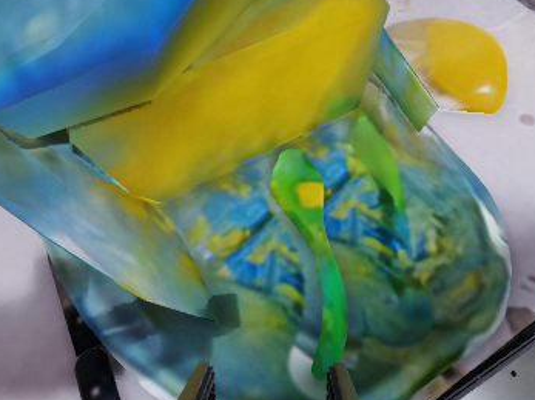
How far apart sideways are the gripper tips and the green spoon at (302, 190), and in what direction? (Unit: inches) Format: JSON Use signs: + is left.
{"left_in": -0.8}
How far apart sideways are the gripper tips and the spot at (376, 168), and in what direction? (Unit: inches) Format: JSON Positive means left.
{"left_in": -3.4}
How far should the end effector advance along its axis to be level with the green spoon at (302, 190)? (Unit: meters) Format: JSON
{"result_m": 0.140}
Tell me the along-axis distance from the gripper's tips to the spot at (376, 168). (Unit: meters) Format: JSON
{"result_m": 0.160}
